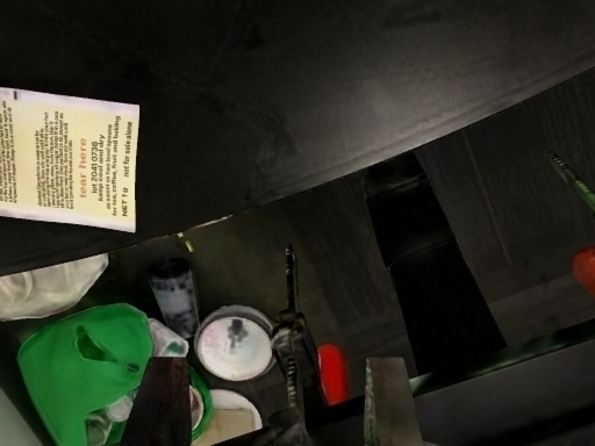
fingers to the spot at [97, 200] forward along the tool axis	15.2 cm
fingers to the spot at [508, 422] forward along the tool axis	18.2 cm
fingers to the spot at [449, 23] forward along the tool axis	15.2 cm
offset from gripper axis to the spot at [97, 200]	Left 8.1 cm; down 1.2 cm
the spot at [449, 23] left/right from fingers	Right 6.2 cm
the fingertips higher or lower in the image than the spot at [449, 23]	Lower
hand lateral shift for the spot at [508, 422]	Right 11.8 cm
